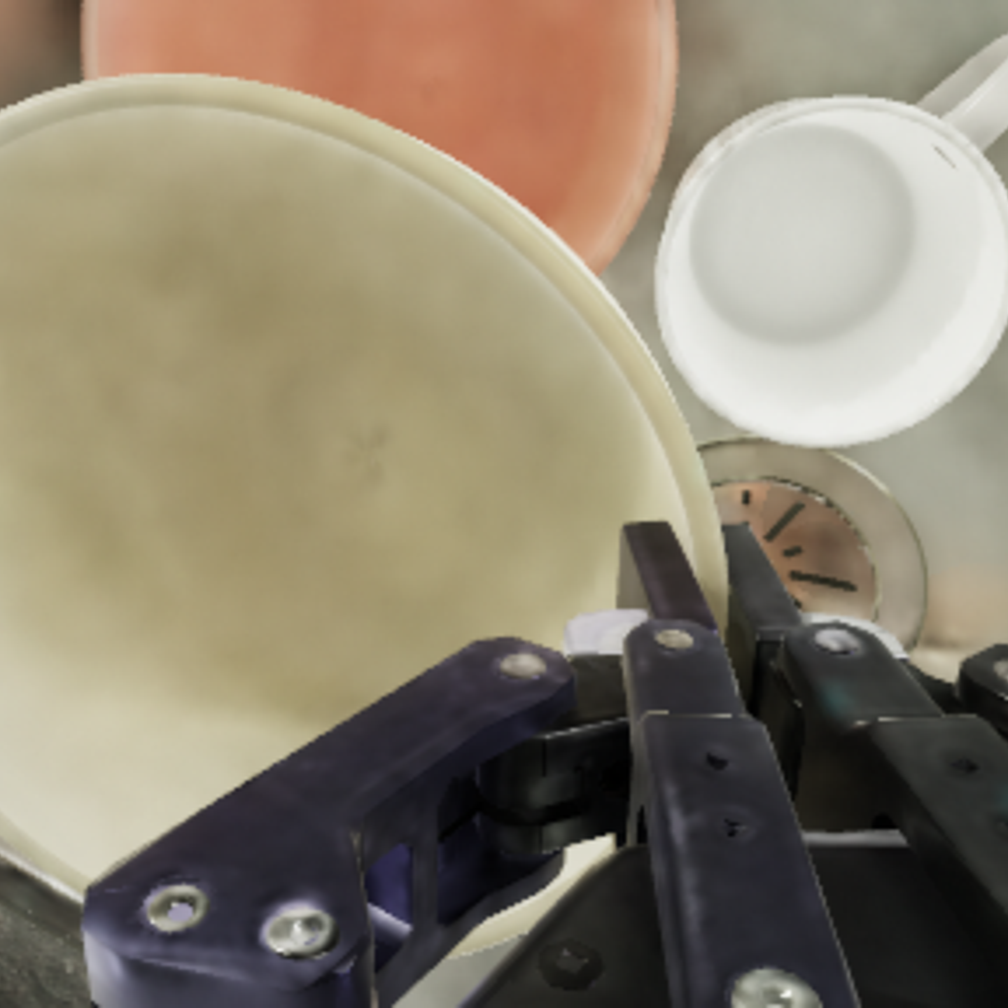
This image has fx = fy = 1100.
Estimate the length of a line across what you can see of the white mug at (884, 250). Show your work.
Physical size ≈ 7.3 cm
Edges: (837, 98), (934, 409)
Size in the image = √((934 - 837)² + (409 - 98)²) = 326 px
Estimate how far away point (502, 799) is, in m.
0.122
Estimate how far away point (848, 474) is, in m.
0.357
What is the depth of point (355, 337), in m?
0.225
